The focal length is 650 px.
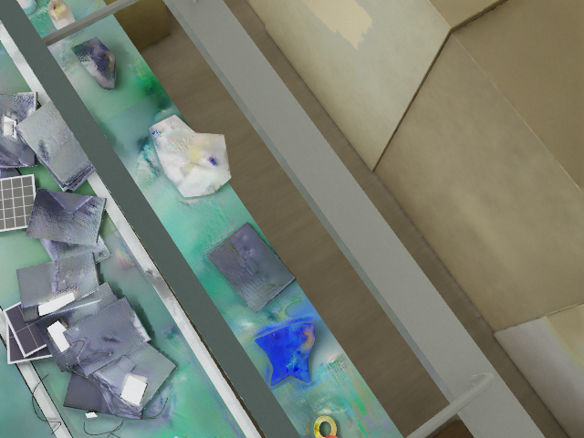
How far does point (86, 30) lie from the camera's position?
85.42 inches

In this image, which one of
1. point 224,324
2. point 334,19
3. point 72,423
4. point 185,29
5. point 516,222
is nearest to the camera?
point 224,324

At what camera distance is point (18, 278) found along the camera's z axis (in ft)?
6.165

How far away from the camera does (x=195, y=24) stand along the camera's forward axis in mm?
915

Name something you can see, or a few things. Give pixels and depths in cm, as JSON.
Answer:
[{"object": "labelled panel", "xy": [127, 385], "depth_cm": 182.4}]

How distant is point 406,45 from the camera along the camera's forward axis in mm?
2118

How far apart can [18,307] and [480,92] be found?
1491mm

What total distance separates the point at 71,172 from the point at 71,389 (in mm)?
628

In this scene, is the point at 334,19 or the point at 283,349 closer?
the point at 283,349

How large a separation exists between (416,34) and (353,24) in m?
0.377

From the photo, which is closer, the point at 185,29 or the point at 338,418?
the point at 185,29

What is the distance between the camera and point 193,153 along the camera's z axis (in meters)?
2.015

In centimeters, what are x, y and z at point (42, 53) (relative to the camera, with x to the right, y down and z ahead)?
(-30.4, -20.2, 78.9)

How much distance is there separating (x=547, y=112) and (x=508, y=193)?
1.109 feet

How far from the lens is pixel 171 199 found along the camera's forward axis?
202.0cm

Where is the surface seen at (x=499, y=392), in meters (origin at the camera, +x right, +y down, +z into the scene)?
(0.256, 0.214, 0.797)

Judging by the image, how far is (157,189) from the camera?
6.648ft

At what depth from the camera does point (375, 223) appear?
33.43 inches
